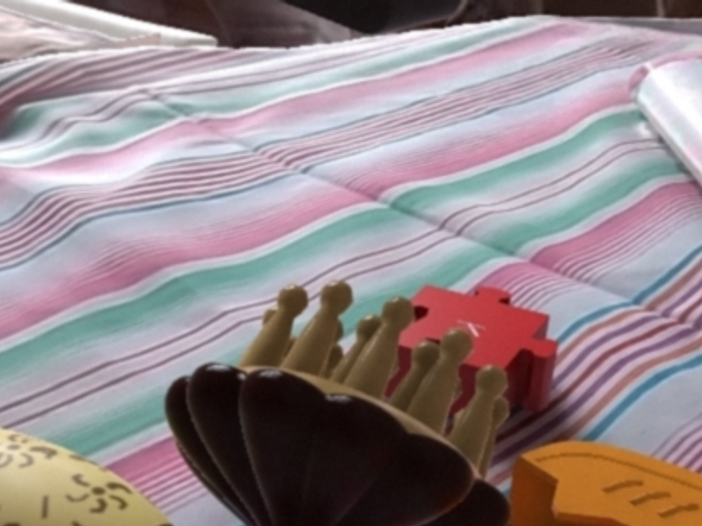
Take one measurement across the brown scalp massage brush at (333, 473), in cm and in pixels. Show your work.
Physical size ≈ 5.2 cm
Opposite edges: (213, 494), (493, 446)
Apparent size = √((493 - 213)² + (494 - 446)²) = 284 px
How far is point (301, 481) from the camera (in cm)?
16.3
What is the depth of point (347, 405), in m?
0.153
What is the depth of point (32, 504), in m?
0.179
